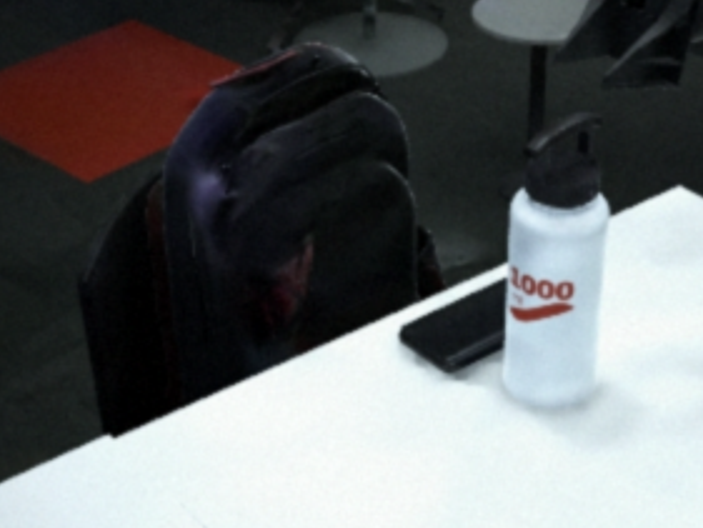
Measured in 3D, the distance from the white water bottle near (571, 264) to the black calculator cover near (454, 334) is 0.2 m.
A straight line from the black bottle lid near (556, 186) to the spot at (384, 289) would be 0.4 m long.
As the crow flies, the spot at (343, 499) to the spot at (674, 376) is 0.4 m.
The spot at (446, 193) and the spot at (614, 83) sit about 2.0 m from each other.
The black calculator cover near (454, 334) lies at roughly 1.6 m from the camera.
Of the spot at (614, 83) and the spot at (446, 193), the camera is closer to the spot at (614, 83).
